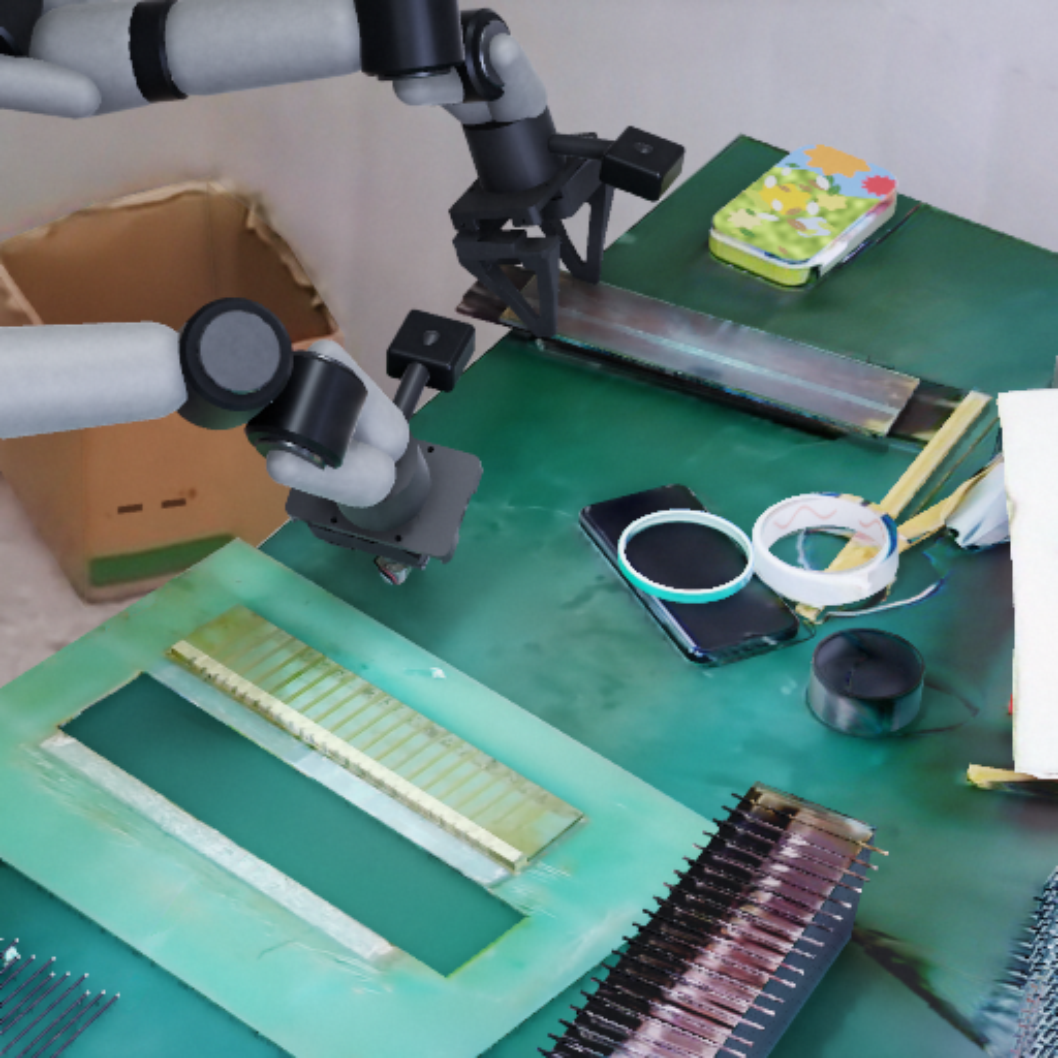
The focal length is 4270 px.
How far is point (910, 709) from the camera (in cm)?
247.8
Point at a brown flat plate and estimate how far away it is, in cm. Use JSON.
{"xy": [798, 387], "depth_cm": 271.9}
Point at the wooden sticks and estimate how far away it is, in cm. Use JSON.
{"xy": [961, 420], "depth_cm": 271.5}
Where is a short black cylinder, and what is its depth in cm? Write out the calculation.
Location: (852, 674)
Edge pixels: (810, 672), (921, 688)
Span in the image = √((921 - 810)² + (688 - 672)²) = 112 px
True span ≈ 6.5 cm
Distance = focal length · true span / span in the image = 4270 · 6.5 / 112 = 247.8 cm
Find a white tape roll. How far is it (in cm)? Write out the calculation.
Location: (870, 519)
Edge pixels: (754, 548), (898, 548)
Span in the image = 898 - 754 = 144 px
True span ≈ 8.7 cm
Distance = focal length · true span / span in the image = 4270 · 8.7 / 144 = 258.0 cm
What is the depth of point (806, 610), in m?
2.557
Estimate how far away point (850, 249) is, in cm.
286.8
